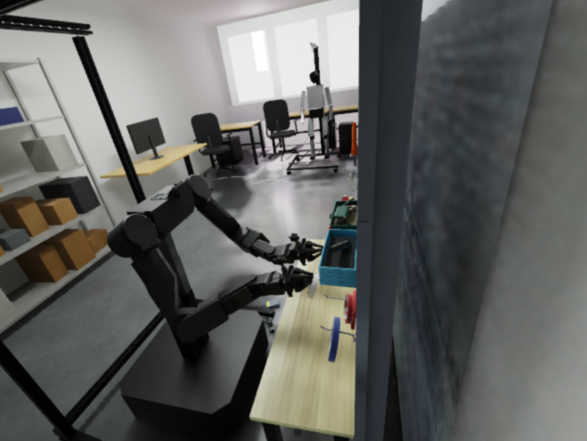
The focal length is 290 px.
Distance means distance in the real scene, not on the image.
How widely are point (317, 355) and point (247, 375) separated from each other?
64.6 cm

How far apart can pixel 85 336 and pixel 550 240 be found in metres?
2.604

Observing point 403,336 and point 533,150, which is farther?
point 403,336

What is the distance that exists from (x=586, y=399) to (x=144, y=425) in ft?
5.905

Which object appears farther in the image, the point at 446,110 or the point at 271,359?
the point at 271,359

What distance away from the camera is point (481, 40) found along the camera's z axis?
1.244 ft

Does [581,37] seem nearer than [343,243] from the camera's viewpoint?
Yes

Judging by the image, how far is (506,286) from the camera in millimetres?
318

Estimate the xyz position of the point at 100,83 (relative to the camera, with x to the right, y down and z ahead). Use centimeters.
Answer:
(-99.7, -70.4, 142.5)

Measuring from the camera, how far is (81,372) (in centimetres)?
172.7

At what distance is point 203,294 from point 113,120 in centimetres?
140.3

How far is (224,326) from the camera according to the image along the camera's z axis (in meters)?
1.624

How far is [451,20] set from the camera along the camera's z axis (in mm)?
512

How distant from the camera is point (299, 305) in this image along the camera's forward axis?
1166 millimetres

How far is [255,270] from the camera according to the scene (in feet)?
8.210

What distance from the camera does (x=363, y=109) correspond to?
0.930ft

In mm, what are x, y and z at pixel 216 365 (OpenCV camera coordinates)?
(-385, 724, 1398)

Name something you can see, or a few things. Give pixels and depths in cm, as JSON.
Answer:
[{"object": "blue tape roll", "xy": [335, 333], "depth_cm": 71.3}]
